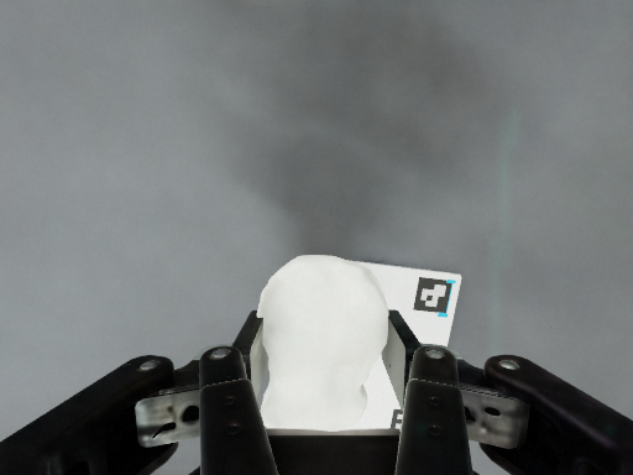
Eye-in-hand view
Prompt: Please determine whether point (299,259) is closer to the camera than point (626,192). True or false?
Response: True.

Prompt: So how far away from us is point (373,99) in this picture in meters?
Response: 0.184

Prompt: Please report the distance between the lens and point (202,64). Measure in meters.
Response: 0.180

Prompt: Please report the distance between the lens and point (9,421). Measure in meters.
Response: 0.214

